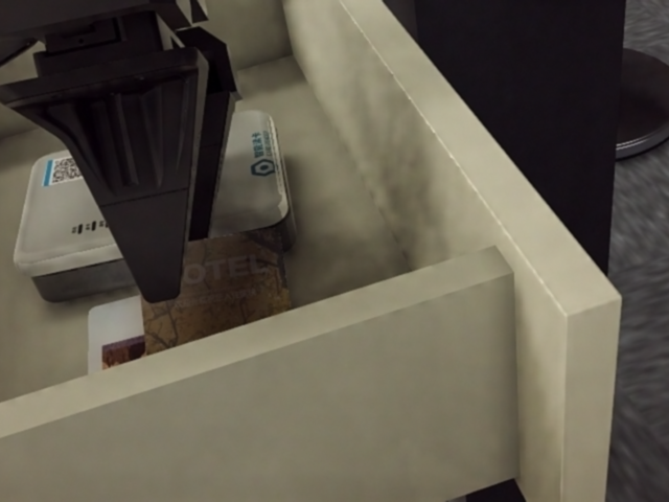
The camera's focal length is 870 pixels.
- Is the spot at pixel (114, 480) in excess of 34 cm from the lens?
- No
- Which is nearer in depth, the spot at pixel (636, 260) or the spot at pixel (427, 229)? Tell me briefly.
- The spot at pixel (427, 229), I think.
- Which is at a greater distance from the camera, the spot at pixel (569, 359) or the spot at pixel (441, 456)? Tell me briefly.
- Probably the spot at pixel (441, 456).
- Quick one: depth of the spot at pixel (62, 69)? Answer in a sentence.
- It's about 24.1 cm away.
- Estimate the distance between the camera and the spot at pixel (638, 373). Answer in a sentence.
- It's about 107.8 cm away.
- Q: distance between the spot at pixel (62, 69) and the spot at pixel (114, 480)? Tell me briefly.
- Roughly 11.4 cm in a straight line.
